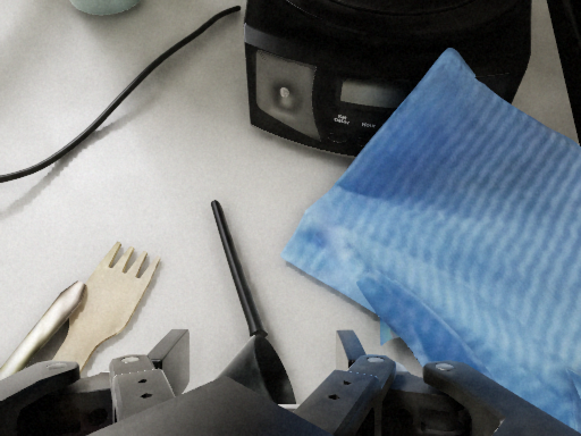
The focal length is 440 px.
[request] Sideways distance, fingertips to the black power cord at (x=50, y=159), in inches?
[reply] Left by 4.8 inches
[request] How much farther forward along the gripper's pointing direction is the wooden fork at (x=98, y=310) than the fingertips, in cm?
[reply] 2.7 centimeters
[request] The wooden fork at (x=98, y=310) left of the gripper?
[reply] Yes
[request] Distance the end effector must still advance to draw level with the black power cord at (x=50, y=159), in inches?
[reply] 2.7 inches
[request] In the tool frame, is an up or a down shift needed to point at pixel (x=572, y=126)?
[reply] Up
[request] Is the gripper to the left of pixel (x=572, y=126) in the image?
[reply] Yes
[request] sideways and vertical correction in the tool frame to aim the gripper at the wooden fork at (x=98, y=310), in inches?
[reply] Left by 3.1 inches, then up by 0.4 inches
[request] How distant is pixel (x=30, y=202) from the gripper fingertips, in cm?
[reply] 15.6 centimeters
